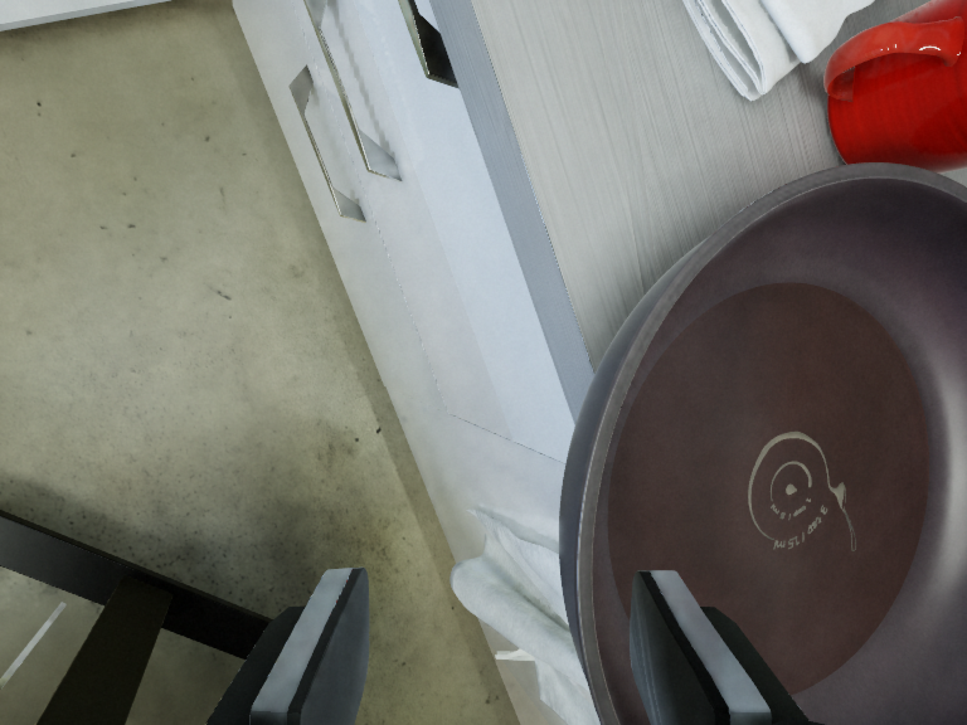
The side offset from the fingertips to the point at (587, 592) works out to 3.3 cm to the right.
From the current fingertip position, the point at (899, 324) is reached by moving 23.1 cm to the right, 3.4 cm up and 22.8 cm forward.
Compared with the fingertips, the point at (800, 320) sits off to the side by 16.2 cm to the right.
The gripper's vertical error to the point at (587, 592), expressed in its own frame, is 4.9 cm down.
